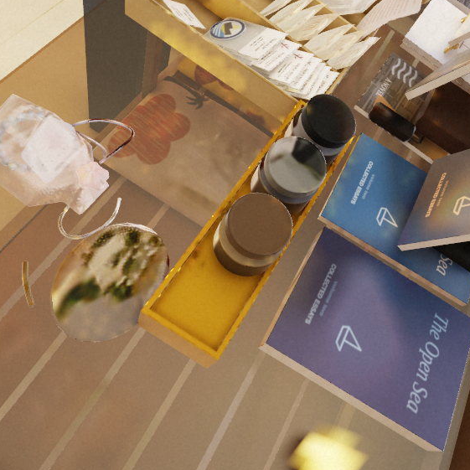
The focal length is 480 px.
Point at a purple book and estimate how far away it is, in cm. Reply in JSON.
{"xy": [336, 319], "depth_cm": 48.7}
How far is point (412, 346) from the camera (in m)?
0.501
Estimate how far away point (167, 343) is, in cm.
45.0
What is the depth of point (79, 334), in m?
0.416
